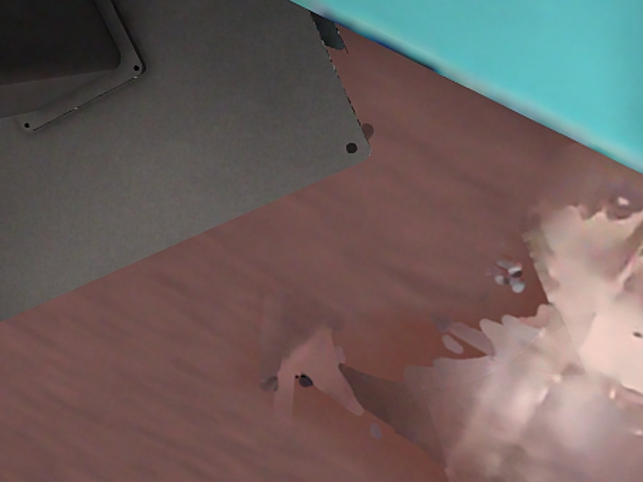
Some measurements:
depth of the surface at x=34, y=159	997 mm
camera depth of the surface at x=88, y=237	1012 mm
the surface at x=288, y=177 z-depth	952 mm
depth at the surface at x=368, y=132	1021 mm
the surface at x=127, y=227 observed depth	1000 mm
